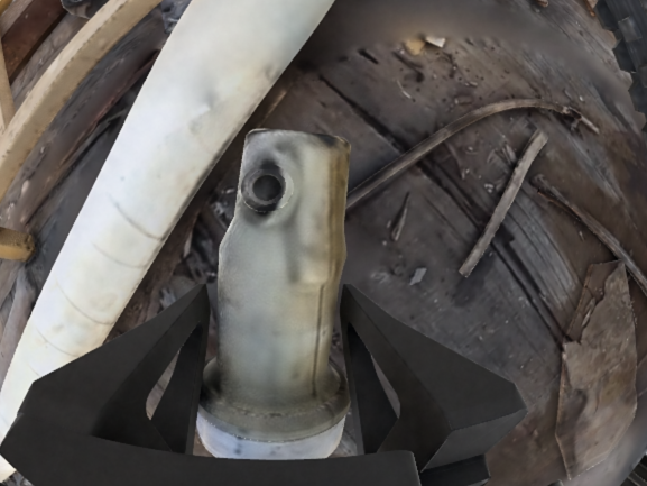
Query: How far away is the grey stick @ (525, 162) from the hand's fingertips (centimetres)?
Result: 18.0 cm
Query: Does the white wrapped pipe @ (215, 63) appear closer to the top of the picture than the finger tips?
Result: yes
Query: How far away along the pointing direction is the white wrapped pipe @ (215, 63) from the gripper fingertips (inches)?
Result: 2.4 in
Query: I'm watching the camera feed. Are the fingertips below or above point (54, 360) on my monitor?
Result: above
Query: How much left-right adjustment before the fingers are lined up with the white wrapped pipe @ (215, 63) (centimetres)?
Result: 2.7 cm to the left
